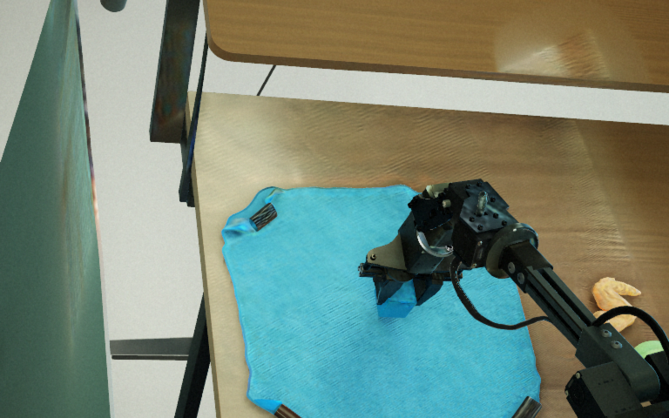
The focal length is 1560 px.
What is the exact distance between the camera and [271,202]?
1.503 meters

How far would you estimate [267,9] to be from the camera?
146.9 cm

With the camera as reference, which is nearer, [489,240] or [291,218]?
[489,240]

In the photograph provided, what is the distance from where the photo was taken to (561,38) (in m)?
1.569

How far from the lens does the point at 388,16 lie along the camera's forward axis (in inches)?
59.51

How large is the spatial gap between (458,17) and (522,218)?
0.216m

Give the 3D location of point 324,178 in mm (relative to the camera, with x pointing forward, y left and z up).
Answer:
(1542, 10, 30)

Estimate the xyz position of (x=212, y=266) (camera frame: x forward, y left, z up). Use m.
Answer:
(1.448, 0.113, -0.053)

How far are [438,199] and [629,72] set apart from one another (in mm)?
360

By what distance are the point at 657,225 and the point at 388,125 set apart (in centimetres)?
30.5

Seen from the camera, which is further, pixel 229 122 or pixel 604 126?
pixel 604 126

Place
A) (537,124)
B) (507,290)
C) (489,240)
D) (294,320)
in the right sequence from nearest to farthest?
1. (489,240)
2. (294,320)
3. (507,290)
4. (537,124)

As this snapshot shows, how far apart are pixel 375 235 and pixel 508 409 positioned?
0.695ft

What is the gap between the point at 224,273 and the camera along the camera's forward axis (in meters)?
1.448

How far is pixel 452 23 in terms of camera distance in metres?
1.533

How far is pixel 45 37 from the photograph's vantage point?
5.503ft

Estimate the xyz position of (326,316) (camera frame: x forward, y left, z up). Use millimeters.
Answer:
(1454, 8, -100)

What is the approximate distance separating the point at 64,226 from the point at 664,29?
2.124ft

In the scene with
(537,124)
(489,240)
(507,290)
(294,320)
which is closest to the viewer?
(489,240)

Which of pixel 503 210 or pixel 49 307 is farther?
pixel 49 307

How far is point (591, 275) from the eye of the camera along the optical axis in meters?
1.581

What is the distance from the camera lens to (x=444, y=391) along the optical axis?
1.450 metres

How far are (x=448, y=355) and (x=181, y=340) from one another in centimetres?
31.6
